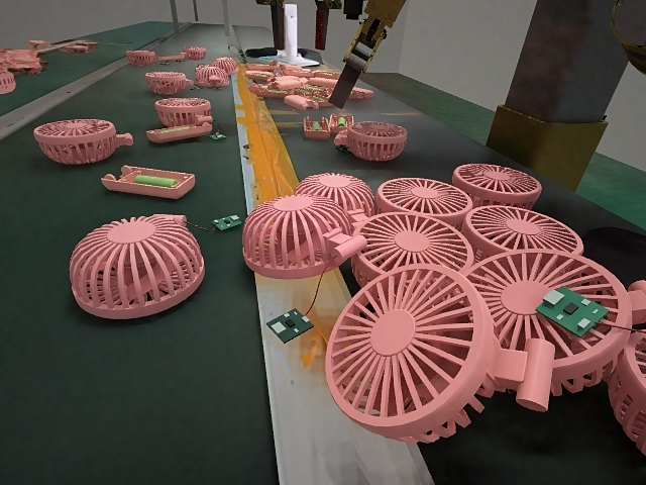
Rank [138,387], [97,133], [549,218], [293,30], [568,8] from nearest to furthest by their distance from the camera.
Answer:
[138,387] < [549,218] < [97,133] < [568,8] < [293,30]

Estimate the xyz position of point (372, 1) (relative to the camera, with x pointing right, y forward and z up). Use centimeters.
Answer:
(6.1, 43.5, 29.2)

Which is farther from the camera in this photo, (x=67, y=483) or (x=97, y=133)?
(x=97, y=133)

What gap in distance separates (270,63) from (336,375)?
1.255m

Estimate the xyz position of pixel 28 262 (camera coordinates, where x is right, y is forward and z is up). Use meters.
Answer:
(-0.249, 0.303, -0.017)

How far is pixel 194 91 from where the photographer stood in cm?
95.3

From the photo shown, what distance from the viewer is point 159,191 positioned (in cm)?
40.6

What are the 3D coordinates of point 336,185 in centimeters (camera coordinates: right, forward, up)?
(1.4, 35.7, 5.7)

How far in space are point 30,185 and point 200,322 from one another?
1.108ft

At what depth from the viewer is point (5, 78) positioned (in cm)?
79.9

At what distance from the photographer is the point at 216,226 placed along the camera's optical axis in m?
0.362

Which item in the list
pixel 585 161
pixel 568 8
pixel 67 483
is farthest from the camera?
pixel 585 161

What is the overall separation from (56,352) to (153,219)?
11.0cm

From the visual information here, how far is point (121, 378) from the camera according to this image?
21.4cm

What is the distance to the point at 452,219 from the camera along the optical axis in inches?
12.59

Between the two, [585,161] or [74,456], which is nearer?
[74,456]

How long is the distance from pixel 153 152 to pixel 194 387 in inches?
17.35

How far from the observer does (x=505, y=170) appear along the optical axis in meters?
0.426

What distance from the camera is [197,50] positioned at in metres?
1.470

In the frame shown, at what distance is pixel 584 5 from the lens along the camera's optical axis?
0.530 metres

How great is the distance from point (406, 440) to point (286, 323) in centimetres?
10.3

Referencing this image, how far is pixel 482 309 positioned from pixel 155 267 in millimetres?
225

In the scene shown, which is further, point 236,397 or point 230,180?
point 230,180
